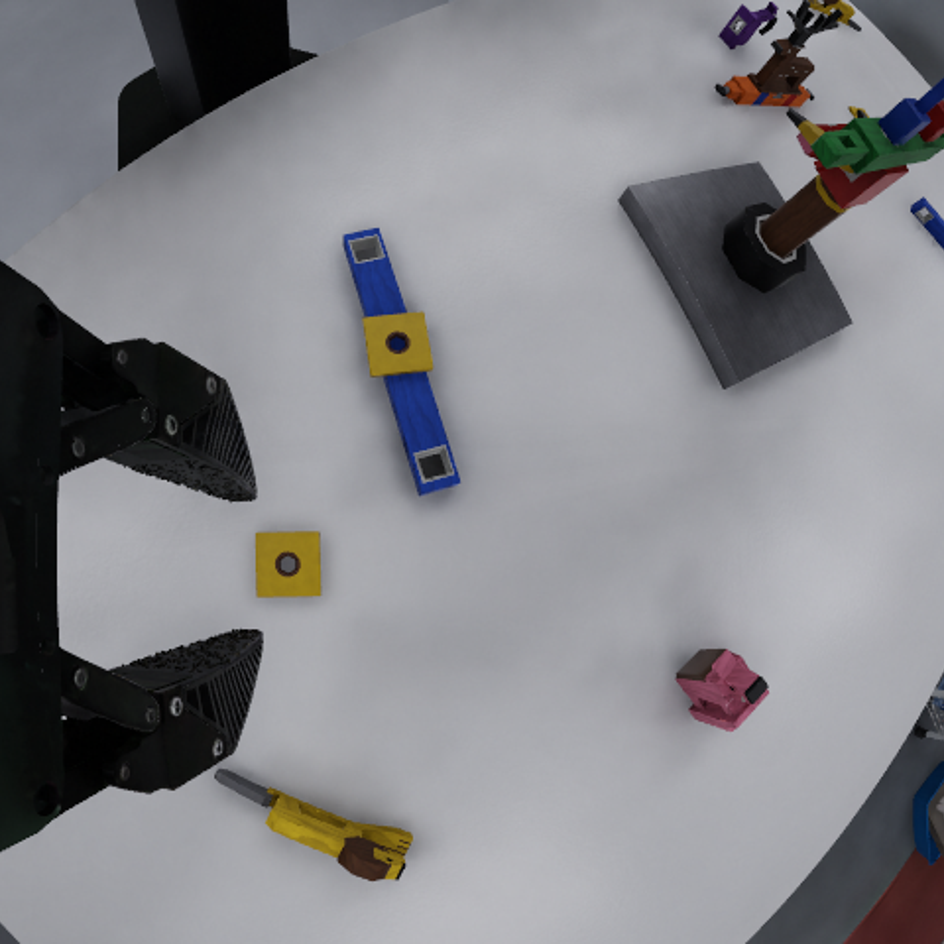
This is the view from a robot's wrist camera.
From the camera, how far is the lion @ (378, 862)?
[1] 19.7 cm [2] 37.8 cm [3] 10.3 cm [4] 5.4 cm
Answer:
1
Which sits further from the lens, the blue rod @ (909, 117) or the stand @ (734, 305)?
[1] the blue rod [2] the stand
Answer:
2
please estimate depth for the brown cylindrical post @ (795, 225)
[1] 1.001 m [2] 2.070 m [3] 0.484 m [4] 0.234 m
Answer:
4
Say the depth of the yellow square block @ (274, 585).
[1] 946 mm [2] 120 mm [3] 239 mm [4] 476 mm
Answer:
3
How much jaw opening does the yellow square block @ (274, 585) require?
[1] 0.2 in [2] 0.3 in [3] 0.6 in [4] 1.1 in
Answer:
4
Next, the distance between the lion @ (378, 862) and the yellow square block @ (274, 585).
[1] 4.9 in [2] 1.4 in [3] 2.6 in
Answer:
1
